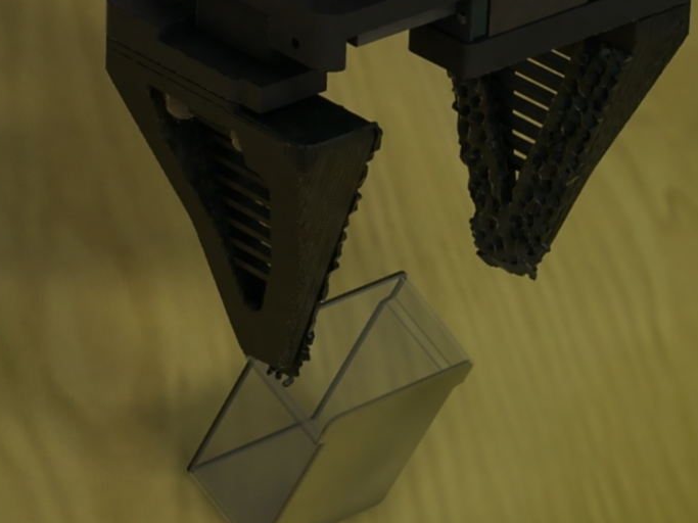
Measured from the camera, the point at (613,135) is 103 centimeters away.
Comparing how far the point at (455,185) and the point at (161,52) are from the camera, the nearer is the point at (161,52).
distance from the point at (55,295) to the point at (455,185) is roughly 13 centimeters
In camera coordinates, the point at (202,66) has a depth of 96 centimeters.
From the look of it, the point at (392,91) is 117 centimeters from the camera.
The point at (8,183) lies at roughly 110 centimeters from the camera.
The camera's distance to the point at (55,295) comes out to 108 centimeters.
